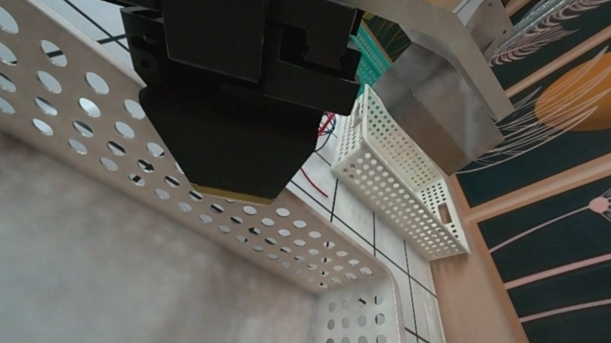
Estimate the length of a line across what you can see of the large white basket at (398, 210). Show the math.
True span ≈ 36.6 cm
Edges: (341, 118), (452, 255)
Span in pixels = √((452 - 341)² + (255 - 118)²) = 176 px
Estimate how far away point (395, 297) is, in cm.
18.2
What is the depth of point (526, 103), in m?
0.583
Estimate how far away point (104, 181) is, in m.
0.141
